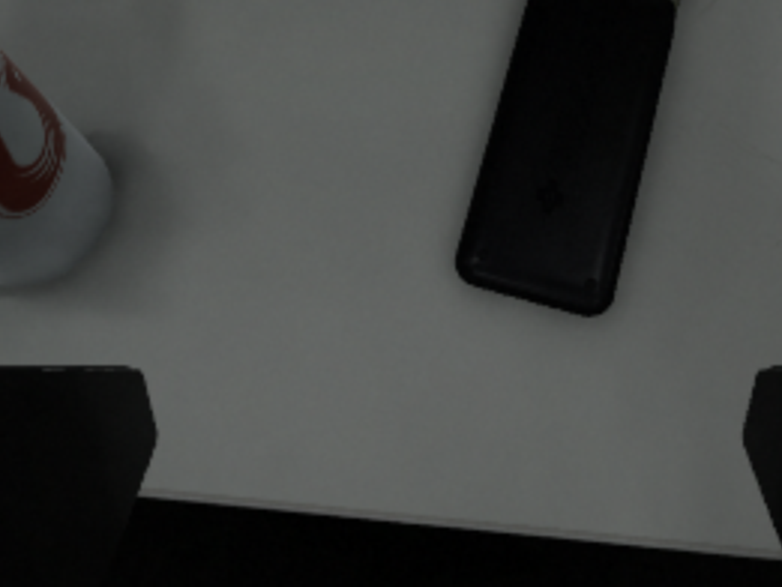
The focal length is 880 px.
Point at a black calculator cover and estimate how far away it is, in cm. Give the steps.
Pixel: (519, 217)
Endpoints: (495, 122), (644, 159)
Size in the image = √((644 - 495)² + (159 - 122)²) = 154 px
Physical size ≈ 8.4 cm
Distance from the camera = focal length × physical size / size in the image = 880 × 8.4 / 154 = 48.0 cm
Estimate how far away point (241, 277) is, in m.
0.470
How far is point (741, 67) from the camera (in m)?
0.519
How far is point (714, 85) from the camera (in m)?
0.515
